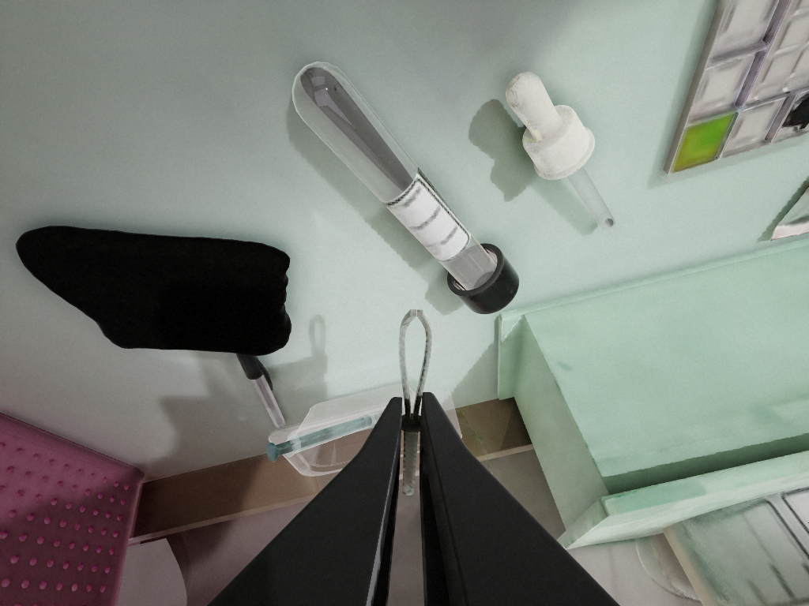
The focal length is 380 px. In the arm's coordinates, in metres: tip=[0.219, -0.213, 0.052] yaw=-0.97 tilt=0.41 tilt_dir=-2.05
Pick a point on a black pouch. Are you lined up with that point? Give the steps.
Black pouch: pixel (221, 283)
Where the gripper would land: (375, 223)
Error right in the picture ≈ -0.071 m
Error up in the picture ≈ -0.013 m
Picture right, in the arm's axes = (cos(yaw), sin(yaw)) = (cos(-0.97), sin(-0.97)) = (0.565, -0.825)
Picture up, in the arm's axes = (-sin(yaw), cos(yaw)) = (0.825, 0.565)
Move = error right * picture right + error up * picture up = -0.071 * (0.565, -0.825) + (-0.013) * (0.825, 0.565) = (-0.051, 0.051) m
Target = tip + move = (0.219, -0.213) + (-0.051, 0.051) = (0.168, -0.162) m
Length of the move = sqrt((-0.051)^2 + 0.051^2) = 0.072 m
Lined up (within 0.02 m)? 0.072 >= 0.02, so no
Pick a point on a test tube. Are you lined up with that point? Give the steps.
Test tube: pixel (442, 237)
Where the gripper would land: (375, 223)
Error right in the picture ≈ 0.027 m
Error up in the picture ≈ 0.007 m (measured parallel to the ground, though from here the point appears below the landing spot)
Picture right, in the arm's axes = (cos(yaw), sin(yaw)) = (cos(-0.97), sin(-0.97)) = (0.565, -0.825)
Picture up, in the arm's axes = (-sin(yaw), cos(yaw)) = (0.825, 0.565)
Move = error right * picture right + error up * picture up = 0.027 * (0.565, -0.825) + 0.007 * (0.825, 0.565) = (0.021, -0.018) m
Target = tip + move = (0.219, -0.213) + (0.021, -0.018) = (0.240, -0.231) m
Length of the move = sqrt(0.021^2 + (-0.018)^2) = 0.028 m
Lined up (within 0.02 m)? 0.028 >= 0.02, so no
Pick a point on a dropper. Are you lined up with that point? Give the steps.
Dropper: pixel (559, 151)
Where the gripper would land: (375, 223)
Error right in the picture ≈ 0.066 m
Error up in the picture ≈ 0.042 m
Picture right, in the arm's axes = (cos(yaw), sin(yaw)) = (cos(-0.97), sin(-0.97)) = (0.565, -0.825)
Picture up, in the arm's axes = (-sin(yaw), cos(yaw)) = (0.825, 0.565)
Move = error right * picture right + error up * picture up = 0.066 * (0.565, -0.825) + 0.042 * (0.825, 0.565) = (0.072, -0.031) m
Target = tip + move = (0.219, -0.213) + (0.072, -0.031) = (0.291, -0.244) m
Length of the move = sqrt(0.072^2 + (-0.031)^2) = 0.078 m
Lined up (within 0.02 m)? 0.078 >= 0.02, so no
